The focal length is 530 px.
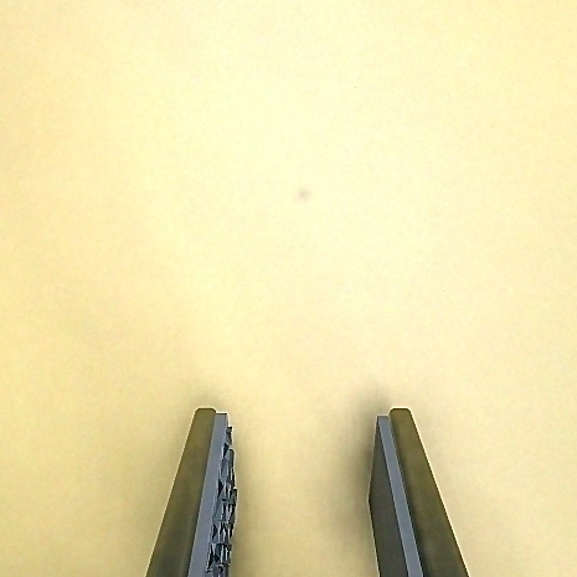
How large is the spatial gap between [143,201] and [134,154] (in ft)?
0.034

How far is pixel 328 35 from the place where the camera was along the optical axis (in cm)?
11.1

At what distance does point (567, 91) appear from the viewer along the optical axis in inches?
4.39

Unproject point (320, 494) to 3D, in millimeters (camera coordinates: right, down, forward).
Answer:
(7, 44, 115)

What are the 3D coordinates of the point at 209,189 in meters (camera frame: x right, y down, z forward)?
(-0.017, -0.021, 0.112)

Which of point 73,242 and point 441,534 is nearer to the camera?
point 441,534

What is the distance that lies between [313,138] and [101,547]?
0.098 m

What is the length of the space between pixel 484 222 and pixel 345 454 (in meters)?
0.058

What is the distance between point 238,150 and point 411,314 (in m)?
0.051

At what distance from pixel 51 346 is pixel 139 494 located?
0.037 meters

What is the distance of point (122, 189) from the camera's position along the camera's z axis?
4.42 inches

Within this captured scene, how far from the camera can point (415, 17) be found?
0.111 m

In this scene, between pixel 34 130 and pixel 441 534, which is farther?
pixel 34 130

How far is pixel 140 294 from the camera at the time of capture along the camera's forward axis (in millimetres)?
113

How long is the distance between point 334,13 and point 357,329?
0.223ft

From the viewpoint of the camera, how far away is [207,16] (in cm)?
11.1

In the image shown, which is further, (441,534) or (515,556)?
(515,556)

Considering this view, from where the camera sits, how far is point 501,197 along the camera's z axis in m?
0.112

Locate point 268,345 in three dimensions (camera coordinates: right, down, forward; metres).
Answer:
(-0.004, 0.012, 0.114)

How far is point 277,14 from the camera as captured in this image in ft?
0.364

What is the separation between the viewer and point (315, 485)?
0.115 m
